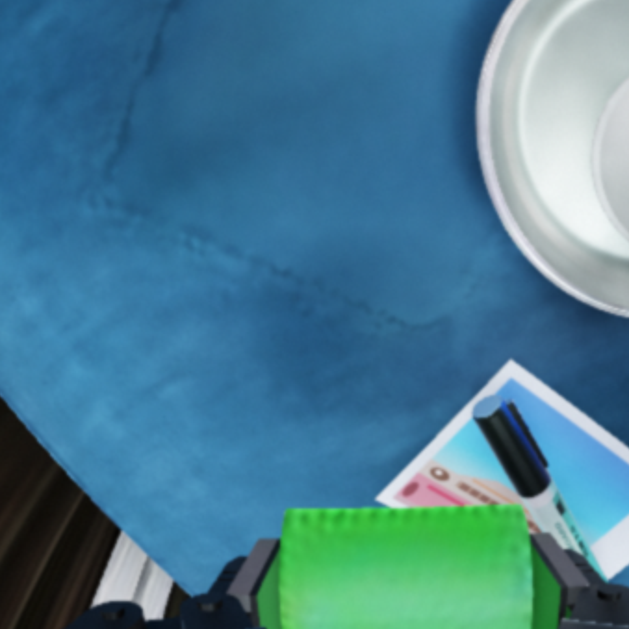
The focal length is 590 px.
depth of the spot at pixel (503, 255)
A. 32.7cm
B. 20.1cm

B

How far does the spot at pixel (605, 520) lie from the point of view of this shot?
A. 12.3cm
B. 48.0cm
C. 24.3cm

C

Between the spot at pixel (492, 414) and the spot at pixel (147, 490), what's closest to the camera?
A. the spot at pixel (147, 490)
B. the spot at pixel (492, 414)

B

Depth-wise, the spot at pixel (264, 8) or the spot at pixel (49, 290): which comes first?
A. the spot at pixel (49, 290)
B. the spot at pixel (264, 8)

B

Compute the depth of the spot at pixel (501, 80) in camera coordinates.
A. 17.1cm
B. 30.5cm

A

